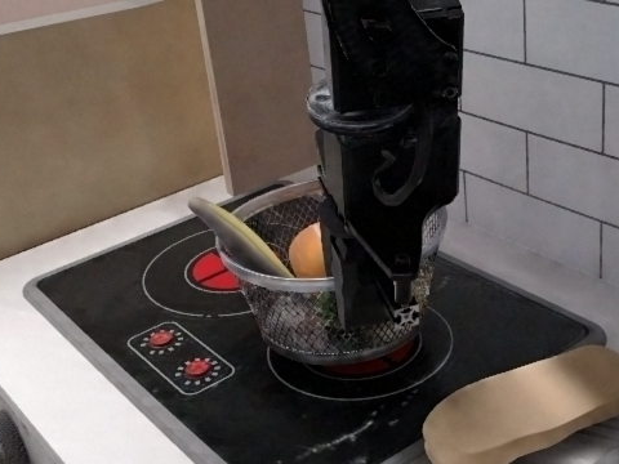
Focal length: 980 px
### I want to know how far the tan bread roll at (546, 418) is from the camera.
38.9 cm

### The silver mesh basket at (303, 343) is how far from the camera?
45.9 cm

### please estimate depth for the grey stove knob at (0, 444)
53.0 cm

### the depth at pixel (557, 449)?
40.2 cm

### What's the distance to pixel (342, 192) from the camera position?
36.7 cm

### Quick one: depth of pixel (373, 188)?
36.6 cm

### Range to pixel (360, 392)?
44.4 cm

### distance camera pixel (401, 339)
44.6 cm

